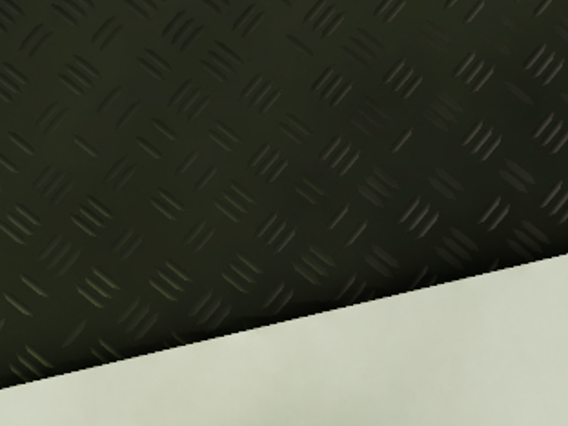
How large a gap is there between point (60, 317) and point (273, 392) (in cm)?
3.9

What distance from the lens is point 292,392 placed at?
0.185 metres

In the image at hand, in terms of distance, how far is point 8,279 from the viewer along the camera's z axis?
0.635 ft

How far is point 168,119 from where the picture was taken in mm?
198

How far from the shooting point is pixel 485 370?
187 millimetres

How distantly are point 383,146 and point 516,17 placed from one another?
3.3cm

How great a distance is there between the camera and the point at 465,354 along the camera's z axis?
7.37 inches

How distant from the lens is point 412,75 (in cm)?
20.1

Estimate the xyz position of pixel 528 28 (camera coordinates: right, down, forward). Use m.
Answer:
(0.042, -0.032, 0.202)

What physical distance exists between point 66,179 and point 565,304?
0.086m

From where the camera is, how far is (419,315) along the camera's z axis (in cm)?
18.8

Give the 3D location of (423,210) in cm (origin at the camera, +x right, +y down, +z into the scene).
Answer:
(2.4, 0.0, 19.8)

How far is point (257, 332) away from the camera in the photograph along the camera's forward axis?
186mm

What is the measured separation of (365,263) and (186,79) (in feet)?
0.144

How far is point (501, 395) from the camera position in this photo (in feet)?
0.612

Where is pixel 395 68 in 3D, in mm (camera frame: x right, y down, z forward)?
(19, -25, 201)
